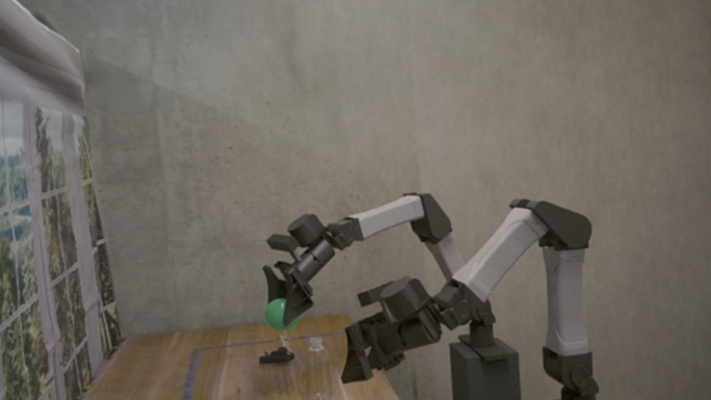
(1) what is distance of the green rounded toy located at [273, 320] to the camera
I need it in meters. Number only.
Solution: 1.38
(2) In terms of depth, which comes first from the camera: the surface at [418, 62] or the clear spray bottle located at [313, 367]?
Solution: clear spray bottle located at [313, 367]
(3) depth of the surface at [145, 320]
I need it in meters. Number only.
Solution: 2.05
(4) 0.9 metres: is the surface at [141, 59] farther than that from the camera?
Solution: Yes.
(5) Give the depth of the surface at [597, 289] relative to the camera. I need it in meters. Number only.
Solution: 2.29
(6) How far is the surface at [683, 112] from where the picture was taken in meters? Number only.
Solution: 2.31
(7) From this vantage point, how far off is the surface at [596, 118] in meters? Number only.
Solution: 2.26
(8) depth from camera for the surface at [279, 99]
I need it in meters. Number only.
Solution: 2.09
